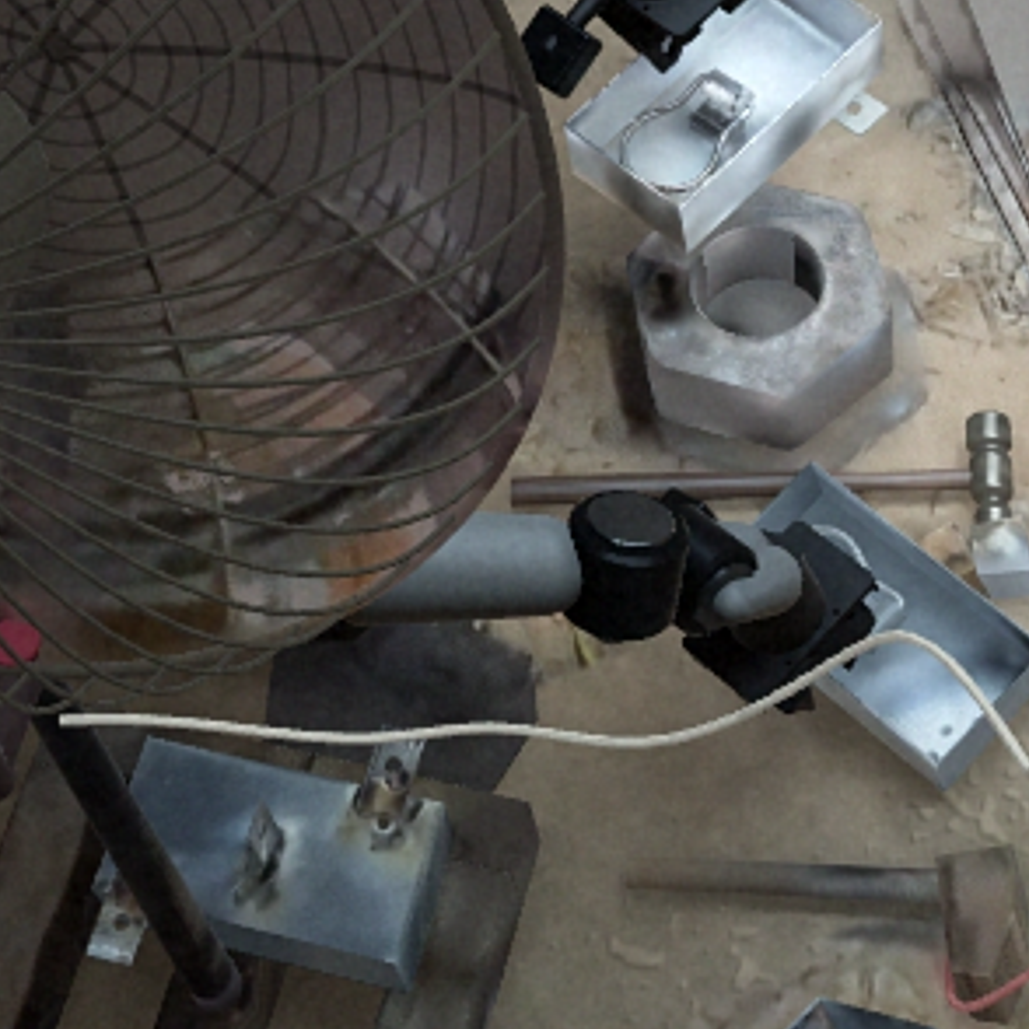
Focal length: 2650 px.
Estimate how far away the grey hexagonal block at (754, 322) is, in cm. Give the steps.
Real span ≈ 15.7 cm
Edges: (644, 350), (884, 290)
Span in the image = √((884 - 644)² + (350 - 290)²) = 247 px
Distance = focal length · real span / span in the image = 2650 · 15.7 / 247 = 168.4 cm
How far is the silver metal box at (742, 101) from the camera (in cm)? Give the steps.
Real span ≈ 19.8 cm
Edges: (624, 209), (853, 2)
Span in the image = √((853 - 624)² + (209 - 2)²) = 309 px
Distance = focal length · real span / span in the image = 2650 · 19.8 / 309 = 169.8 cm
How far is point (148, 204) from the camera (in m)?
1.017
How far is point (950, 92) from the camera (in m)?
1.836
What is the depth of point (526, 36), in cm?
158.4
